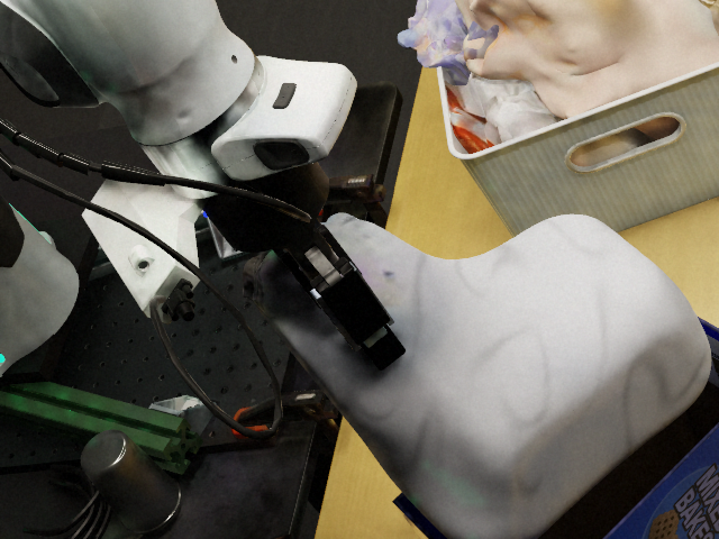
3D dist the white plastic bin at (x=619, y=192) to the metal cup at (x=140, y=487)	0.5 metres
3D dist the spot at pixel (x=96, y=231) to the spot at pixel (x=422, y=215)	0.8 metres
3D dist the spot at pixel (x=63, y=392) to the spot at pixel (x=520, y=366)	0.8 metres
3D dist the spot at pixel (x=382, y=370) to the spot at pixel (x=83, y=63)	0.3 metres
